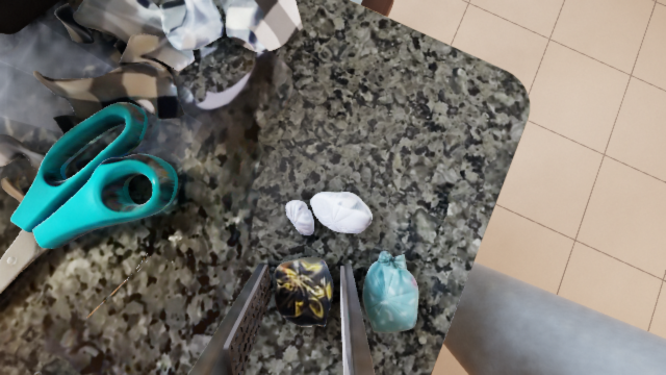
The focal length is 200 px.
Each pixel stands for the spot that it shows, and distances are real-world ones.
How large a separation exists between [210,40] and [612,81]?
177.9 cm

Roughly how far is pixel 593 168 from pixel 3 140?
66.65 inches

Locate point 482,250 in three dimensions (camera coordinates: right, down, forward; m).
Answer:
(0.692, 0.292, 0.912)

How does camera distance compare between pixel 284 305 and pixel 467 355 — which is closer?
pixel 284 305

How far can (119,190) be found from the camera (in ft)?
0.42

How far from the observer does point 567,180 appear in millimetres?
949

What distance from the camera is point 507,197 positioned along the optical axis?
93.4 cm

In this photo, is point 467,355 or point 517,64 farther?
point 517,64

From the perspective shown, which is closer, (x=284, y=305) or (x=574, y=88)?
(x=284, y=305)

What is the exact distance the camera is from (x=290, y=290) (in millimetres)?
123

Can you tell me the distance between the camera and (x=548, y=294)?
0.26 metres

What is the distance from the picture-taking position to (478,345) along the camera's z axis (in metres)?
0.26

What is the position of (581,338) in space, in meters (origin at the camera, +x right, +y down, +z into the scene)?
(0.242, 0.147, 0.192)

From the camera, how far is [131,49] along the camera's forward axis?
134 millimetres

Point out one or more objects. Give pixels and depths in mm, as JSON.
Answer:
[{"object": "white fabric puff", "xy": [341, 219], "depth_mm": 118}, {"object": "teal patterned fabric puff", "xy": [395, 284], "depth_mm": 117}, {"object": "pale checkered scrap", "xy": [202, 26], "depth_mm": 138}, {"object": "teal handled scissors", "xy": [55, 195], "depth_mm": 122}]

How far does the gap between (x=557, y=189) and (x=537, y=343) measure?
1.14 meters

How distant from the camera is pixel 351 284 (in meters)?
0.11

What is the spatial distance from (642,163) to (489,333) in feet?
5.02
